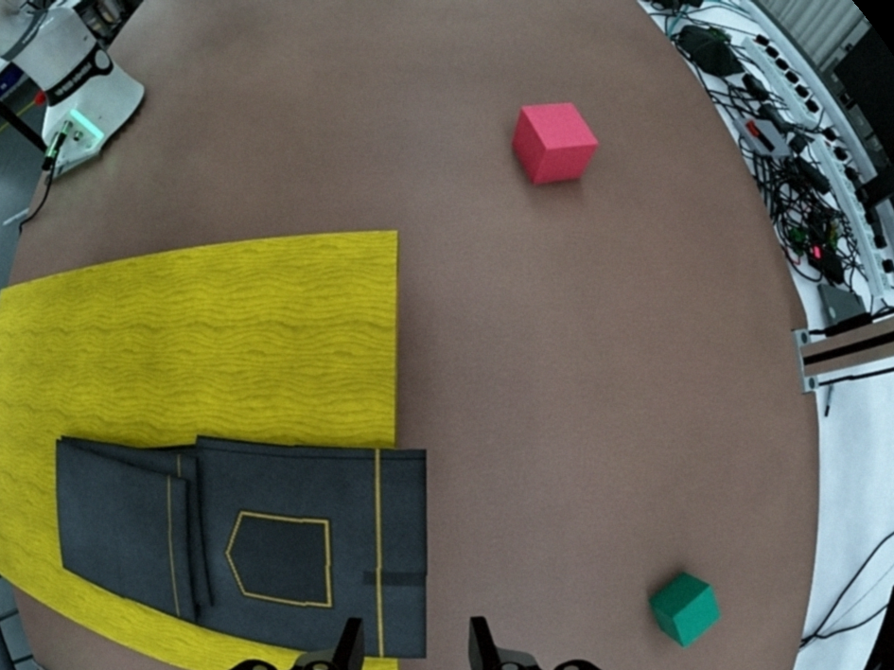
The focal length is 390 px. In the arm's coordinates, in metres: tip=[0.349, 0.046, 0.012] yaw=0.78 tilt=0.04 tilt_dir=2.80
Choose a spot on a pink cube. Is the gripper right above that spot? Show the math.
Pink cube: pixel (556, 147)
Spot straight below the gripper: (420, 567)
Error right in the picture ~ 0.128 m
Error up in the picture ~ 0.345 m
Picture right, in the arm's axes = (cos(yaw), sin(yaw)) = (cos(0.78), sin(0.78)) = (0.711, 0.703)
Picture up, in the arm's axes = (-sin(yaw), cos(yaw)) = (-0.703, 0.711)
Move = error right * picture right + error up * picture up = 0.128 * (0.711, 0.703) + 0.345 * (-0.703, 0.711) = (-0.152, 0.335) m
New position = tip + move = (0.349, 0.046) + (-0.152, 0.335) = (0.197, 0.381) m
Length of the move = sqrt((-0.152)**2 + 0.335**2) = 0.368 m
Lined up (within 0.02 m)? 0.368 >= 0.02, so no
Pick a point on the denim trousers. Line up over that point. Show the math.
Denim trousers: pixel (331, 553)
Spot straight below the gripper: (420, 567)
Error right in the picture ~ -0.057 m
Error up in the picture ~ 0.007 m
Picture right, in the arm's axes = (cos(yaw), sin(yaw)) = (cos(0.78), sin(0.78)) = (0.711, 0.703)
Picture up, in the arm's axes = (-sin(yaw), cos(yaw)) = (-0.703, 0.711)
Move = error right * picture right + error up * picture up = -0.057 * (0.711, 0.703) + 0.007 * (-0.703, 0.711) = (-0.045, -0.035) m
New position = tip + move = (0.349, 0.046) + (-0.045, -0.035) = (0.304, 0.011) m
Length of the move = sqrt((-0.045)**2 + (-0.035)**2) = 0.057 m
Already lined up (within 0.02 m)? 0.057 >= 0.02, so no
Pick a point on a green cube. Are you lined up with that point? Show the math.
Green cube: pixel (673, 614)
Spot straight below the gripper: (420, 567)
Error right in the picture ~ 0.231 m
Error up in the picture ~ -0.094 m
Picture right, in the arm's axes = (cos(yaw), sin(yaw)) = (cos(0.78), sin(0.78)) = (0.711, 0.703)
Picture up, in the arm's axes = (-sin(yaw), cos(yaw)) = (-0.703, 0.711)
Move = error right * picture right + error up * picture up = 0.231 * (0.711, 0.703) + (-0.094) * (-0.703, 0.711) = (0.230, 0.096) m
New position = tip + move = (0.349, 0.046) + (0.230, 0.096) = (0.579, 0.142) m
Length of the move = sqrt(0.230**2 + 0.096**2) = 0.249 m
Lined up (within 0.02 m)? 0.249 >= 0.02, so no
